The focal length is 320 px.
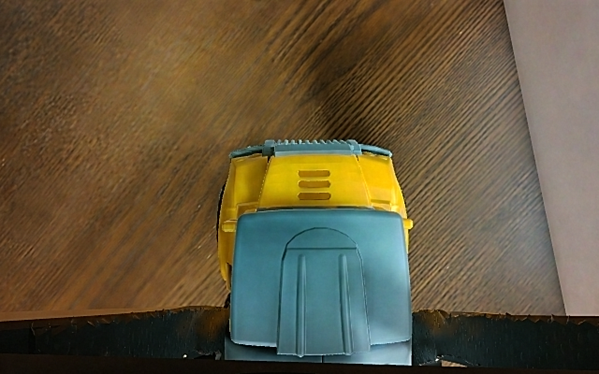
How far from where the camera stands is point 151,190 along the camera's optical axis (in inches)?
5.98

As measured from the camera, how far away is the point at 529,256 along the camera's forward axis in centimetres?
15.8

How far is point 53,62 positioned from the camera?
0.148 meters

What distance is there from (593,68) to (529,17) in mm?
38

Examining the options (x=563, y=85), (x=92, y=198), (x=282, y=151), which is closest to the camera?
(x=282, y=151)

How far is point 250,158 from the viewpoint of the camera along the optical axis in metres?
0.101

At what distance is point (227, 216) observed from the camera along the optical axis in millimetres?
95

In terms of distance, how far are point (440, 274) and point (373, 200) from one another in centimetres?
9.1

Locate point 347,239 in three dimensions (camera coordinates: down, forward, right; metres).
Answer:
(0.011, 0.068, 0.010)

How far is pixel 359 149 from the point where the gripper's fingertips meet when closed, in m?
0.057

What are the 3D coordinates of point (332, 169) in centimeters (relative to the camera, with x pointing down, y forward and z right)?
(-0.5, 8.9, 0.9)

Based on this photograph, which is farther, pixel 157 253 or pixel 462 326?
pixel 157 253

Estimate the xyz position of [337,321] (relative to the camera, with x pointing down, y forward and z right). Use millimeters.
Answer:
(27, 65, 8)

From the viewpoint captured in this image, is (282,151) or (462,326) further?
(282,151)

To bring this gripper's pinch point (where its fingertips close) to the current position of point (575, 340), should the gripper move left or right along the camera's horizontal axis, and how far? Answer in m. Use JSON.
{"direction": "right", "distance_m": 0.026}

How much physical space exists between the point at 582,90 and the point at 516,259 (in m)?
0.081

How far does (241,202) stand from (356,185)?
1.30 inches

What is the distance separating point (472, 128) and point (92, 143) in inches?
7.12

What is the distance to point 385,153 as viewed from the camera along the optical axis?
10.6 centimetres

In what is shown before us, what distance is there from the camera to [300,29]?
5.89 inches

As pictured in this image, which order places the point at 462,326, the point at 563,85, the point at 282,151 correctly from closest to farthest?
the point at 462,326 → the point at 282,151 → the point at 563,85

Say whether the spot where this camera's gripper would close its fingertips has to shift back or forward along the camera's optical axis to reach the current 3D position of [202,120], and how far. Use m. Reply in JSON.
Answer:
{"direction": "forward", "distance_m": 0.059}

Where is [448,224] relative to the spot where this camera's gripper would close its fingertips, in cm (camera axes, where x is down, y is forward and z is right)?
(-2.4, 6.4, 6.8)

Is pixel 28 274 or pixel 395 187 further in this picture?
pixel 28 274

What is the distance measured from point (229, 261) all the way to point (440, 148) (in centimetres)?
11.4

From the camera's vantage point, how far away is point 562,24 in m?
0.124

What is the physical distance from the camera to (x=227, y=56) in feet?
0.490
